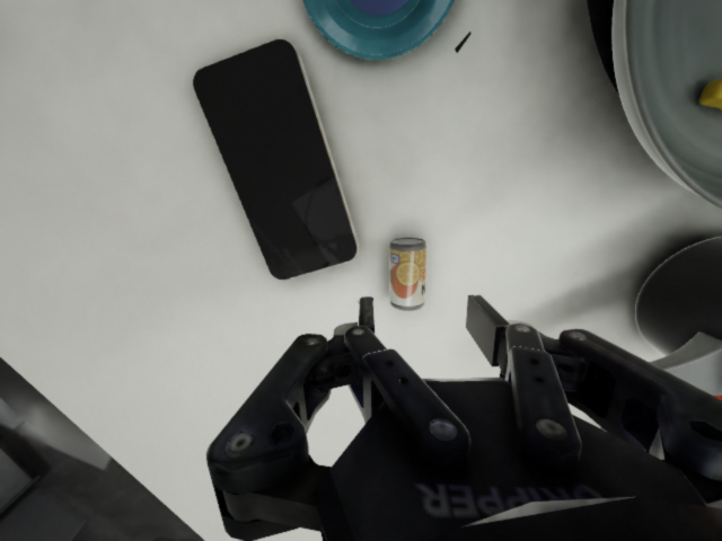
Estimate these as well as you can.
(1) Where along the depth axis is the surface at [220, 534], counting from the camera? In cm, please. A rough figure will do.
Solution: around 33 centimeters
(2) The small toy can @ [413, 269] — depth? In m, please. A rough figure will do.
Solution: around 0.20 meters
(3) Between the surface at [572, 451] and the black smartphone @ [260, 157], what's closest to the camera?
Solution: the surface at [572, 451]
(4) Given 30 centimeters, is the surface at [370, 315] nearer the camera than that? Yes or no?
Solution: yes
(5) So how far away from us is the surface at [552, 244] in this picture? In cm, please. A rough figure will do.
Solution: around 22 centimeters
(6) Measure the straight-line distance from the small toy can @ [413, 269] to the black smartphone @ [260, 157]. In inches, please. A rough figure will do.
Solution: around 5 inches
